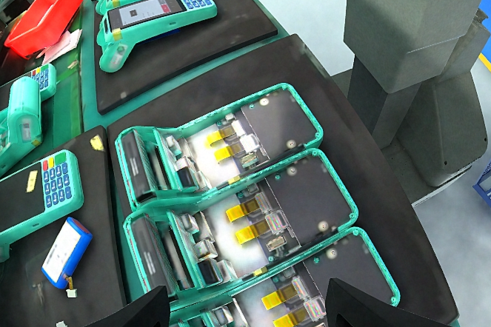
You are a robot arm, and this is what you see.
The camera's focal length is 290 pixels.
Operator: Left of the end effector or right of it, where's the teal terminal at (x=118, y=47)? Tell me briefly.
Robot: Left, I think.
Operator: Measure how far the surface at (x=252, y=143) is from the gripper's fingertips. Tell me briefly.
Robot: Looks like 173 mm.
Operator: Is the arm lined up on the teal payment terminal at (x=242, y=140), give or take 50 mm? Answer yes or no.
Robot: yes
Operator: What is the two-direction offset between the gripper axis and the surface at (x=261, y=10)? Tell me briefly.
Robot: Slide 23 mm right and 186 mm up.
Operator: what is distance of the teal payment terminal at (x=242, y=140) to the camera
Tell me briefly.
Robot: It's about 262 mm away.
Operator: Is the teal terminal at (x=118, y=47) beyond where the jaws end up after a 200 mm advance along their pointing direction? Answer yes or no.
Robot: yes
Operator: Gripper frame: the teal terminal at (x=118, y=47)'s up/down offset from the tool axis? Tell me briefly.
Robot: Roughly 139 mm up.
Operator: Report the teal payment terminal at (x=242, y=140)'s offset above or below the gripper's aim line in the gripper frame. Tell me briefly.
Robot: It's 29 mm up in the gripper's frame.
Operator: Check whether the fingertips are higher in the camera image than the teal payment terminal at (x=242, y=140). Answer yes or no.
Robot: No.
